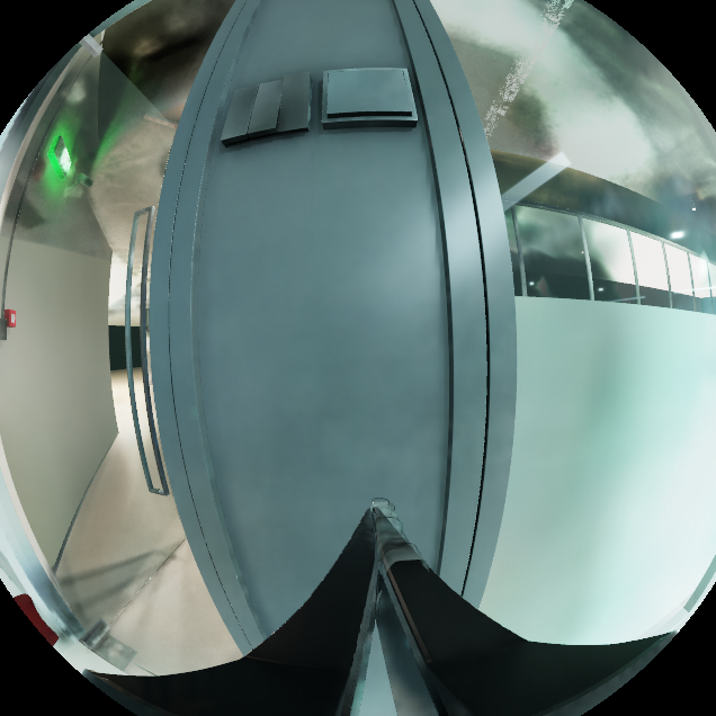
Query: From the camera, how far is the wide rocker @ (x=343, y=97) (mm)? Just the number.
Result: 190
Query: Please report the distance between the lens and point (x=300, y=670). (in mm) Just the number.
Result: 23
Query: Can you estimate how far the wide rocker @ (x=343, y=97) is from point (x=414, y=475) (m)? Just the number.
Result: 0.342
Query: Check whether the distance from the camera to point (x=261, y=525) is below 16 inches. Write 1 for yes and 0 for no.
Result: 1
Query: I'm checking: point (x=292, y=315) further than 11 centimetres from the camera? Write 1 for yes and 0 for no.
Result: 1
